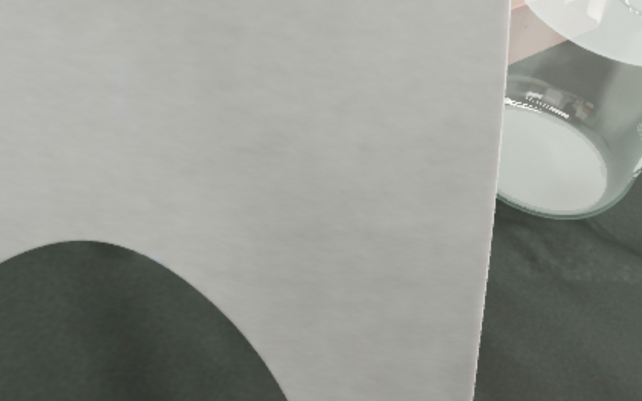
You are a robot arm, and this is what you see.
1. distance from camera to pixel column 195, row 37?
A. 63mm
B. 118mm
A
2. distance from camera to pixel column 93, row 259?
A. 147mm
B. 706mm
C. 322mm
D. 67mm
C
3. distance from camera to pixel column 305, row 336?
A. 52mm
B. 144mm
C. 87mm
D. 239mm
C
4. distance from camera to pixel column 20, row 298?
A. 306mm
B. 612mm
A
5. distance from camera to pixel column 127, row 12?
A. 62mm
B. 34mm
A
